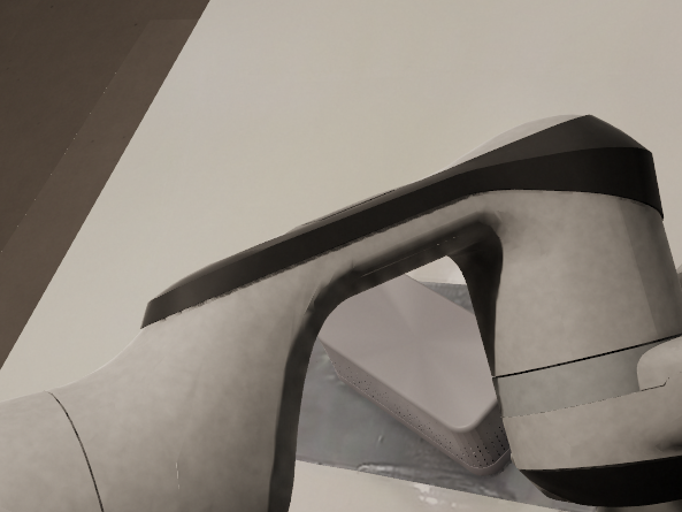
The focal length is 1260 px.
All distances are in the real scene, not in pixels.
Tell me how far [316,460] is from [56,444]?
51.0 cm

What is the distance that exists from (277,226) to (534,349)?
569 mm

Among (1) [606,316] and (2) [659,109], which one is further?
(2) [659,109]

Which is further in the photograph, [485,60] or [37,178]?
[37,178]

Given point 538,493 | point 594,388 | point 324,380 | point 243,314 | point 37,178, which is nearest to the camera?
point 243,314

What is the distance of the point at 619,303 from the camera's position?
0.559m

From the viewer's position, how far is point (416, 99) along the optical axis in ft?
3.768

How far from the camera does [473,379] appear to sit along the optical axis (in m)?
0.864

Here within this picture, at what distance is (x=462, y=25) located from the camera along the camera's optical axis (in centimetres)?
118.8

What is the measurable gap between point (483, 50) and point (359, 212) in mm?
659

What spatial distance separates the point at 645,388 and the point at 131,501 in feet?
0.771

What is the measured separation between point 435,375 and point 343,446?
10.7 centimetres

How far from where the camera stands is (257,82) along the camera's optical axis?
1.255 m

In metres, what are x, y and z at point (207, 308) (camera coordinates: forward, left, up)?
(0.494, 0.053, -0.021)

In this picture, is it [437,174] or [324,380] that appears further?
[324,380]

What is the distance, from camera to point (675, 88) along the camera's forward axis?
103.8 cm

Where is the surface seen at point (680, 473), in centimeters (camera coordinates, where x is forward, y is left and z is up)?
(56.6, -14.9, -9.6)

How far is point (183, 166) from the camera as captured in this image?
121.7cm

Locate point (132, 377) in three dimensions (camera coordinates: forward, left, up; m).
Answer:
(0.475, 0.079, -0.046)

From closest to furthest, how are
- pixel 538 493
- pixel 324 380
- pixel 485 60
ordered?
pixel 538 493
pixel 324 380
pixel 485 60

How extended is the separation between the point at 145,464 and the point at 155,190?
781mm

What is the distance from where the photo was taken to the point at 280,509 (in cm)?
47.9

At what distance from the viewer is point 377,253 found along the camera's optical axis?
53.0 centimetres
